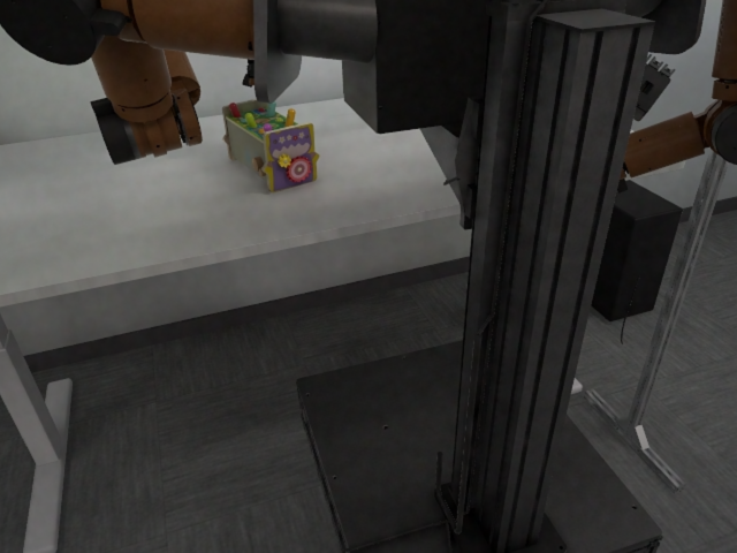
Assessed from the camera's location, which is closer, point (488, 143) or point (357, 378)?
point (488, 143)

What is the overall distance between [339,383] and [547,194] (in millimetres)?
851

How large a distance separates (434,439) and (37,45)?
0.970 metres

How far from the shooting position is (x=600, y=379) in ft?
6.328

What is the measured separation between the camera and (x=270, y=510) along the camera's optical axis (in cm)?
155.0

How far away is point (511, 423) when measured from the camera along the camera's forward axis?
82.5cm

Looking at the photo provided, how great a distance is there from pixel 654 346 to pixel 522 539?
771mm

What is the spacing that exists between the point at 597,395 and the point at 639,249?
53.8cm

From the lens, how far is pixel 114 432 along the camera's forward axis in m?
1.792

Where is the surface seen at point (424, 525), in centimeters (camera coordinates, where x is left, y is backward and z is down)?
(-9.9, -104.3, 44.4)

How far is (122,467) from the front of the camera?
5.517 ft

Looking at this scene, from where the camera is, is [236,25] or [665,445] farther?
[665,445]

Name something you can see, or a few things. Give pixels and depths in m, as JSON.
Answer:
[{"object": "colourful wooden peg toy", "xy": [279, 153], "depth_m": 1.252}]

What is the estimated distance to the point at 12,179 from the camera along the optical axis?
139.9cm

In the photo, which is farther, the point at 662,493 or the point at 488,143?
the point at 662,493

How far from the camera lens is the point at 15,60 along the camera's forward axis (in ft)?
5.102

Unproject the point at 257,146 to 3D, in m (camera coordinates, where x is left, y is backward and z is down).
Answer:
(0.244, -1.282, -0.285)

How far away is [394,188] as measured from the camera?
1292 mm
